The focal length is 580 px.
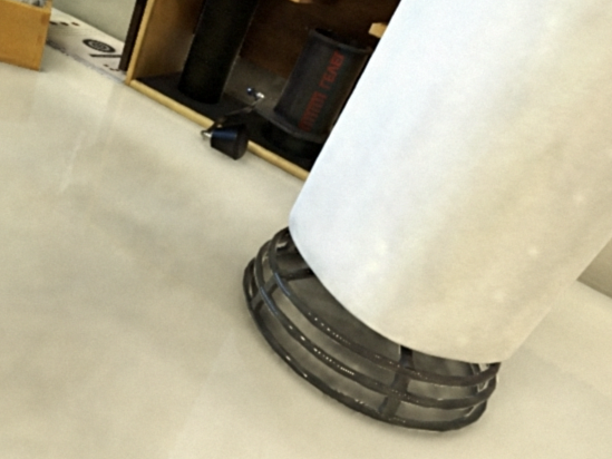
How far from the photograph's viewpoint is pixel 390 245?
12.34 inches

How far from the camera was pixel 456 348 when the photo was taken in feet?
1.092

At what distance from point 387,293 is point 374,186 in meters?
0.055

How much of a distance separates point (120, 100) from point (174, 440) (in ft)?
1.372

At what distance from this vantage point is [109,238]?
0.364 metres

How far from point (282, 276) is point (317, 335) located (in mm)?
50

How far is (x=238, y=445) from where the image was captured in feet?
0.898

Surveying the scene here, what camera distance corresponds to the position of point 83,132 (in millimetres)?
480

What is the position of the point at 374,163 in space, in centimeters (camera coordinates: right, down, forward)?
(3.0, -3.4, 32.2)

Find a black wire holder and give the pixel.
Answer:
(402, 373)

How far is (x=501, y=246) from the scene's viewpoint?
0.302m

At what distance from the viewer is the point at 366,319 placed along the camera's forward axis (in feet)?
1.074

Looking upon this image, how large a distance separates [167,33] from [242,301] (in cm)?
39.7

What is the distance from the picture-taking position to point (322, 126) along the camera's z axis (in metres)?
0.615

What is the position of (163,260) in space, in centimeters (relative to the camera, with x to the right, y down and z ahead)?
(-9.5, 2.0, 37.2)
